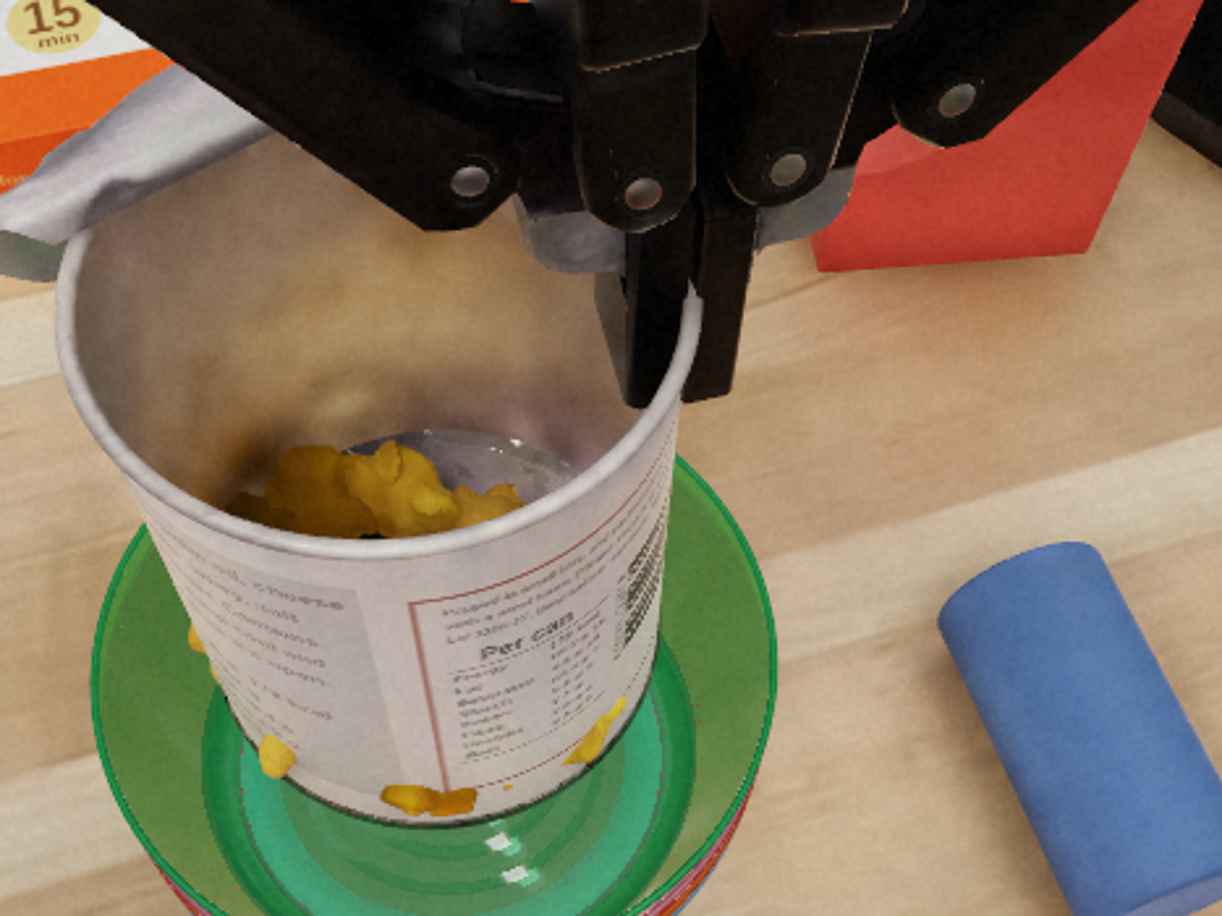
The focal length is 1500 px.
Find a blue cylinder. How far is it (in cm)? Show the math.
Location: (1136, 778)
Edges: (1010, 781), (1176, 698)
Size in the image = sqrt((1176 - 1010)^2 + (781 - 698)^2) = 186 px
Real size ≈ 3.7 cm
Depth = focal length * real size / size in the image = 1500 * 3.7 / 186 = 29.8 cm
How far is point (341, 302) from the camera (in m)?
0.233
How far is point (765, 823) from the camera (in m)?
0.326
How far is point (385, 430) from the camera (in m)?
0.266
